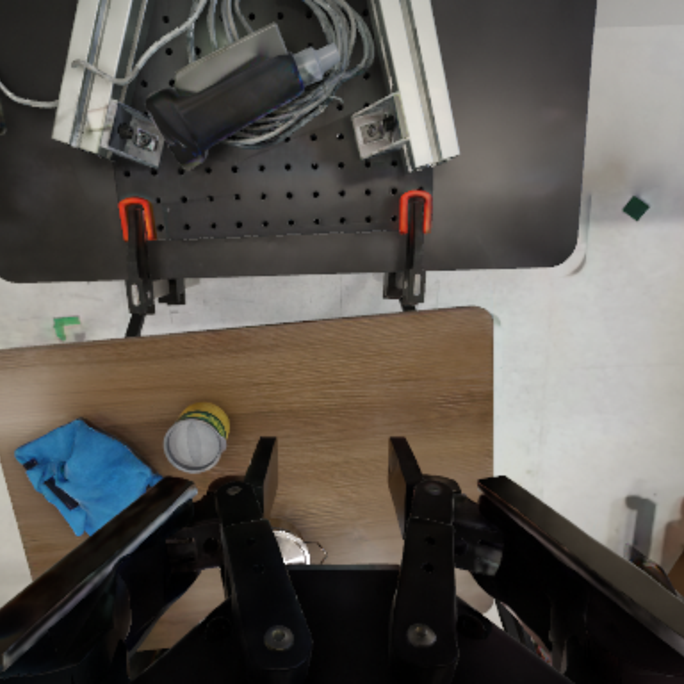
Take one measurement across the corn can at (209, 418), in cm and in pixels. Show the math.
Real span ≈ 5.7 cm
Edge pixels: (183, 410), (229, 424)
Span in the image = √((229 − 183)² + (424 − 410)²) = 48 px
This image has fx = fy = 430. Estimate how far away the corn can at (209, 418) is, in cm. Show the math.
Depth = focal length × real span ÷ span in the image = 430 × 5.7 ÷ 48 = 51.1 cm
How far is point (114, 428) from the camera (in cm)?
53.5
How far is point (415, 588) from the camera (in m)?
0.087
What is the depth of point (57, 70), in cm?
39.2
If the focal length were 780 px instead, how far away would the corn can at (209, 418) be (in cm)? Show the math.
Depth = focal length × real span ÷ span in the image = 780 × 5.7 ÷ 48 = 92.6 cm
